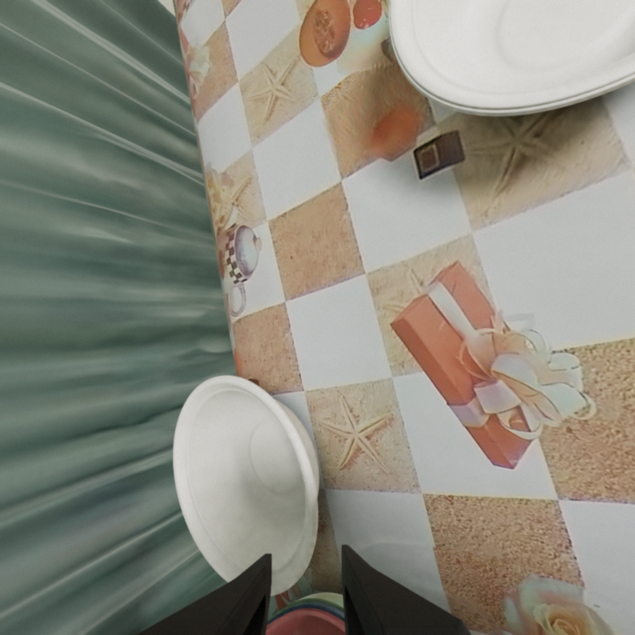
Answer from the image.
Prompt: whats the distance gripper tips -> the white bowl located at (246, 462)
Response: about 136 mm

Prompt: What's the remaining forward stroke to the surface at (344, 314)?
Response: about 66 mm

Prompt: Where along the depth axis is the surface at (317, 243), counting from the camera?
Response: about 218 mm

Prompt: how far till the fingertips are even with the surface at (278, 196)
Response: about 93 mm

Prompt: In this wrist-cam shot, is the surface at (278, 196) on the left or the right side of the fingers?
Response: left

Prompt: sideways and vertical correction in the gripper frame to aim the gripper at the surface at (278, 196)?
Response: 26 mm to the left; 211 mm up

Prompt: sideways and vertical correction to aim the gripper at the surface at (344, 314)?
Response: 23 mm to the right; 114 mm up

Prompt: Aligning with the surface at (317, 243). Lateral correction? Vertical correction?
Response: 5 mm to the right; 166 mm up

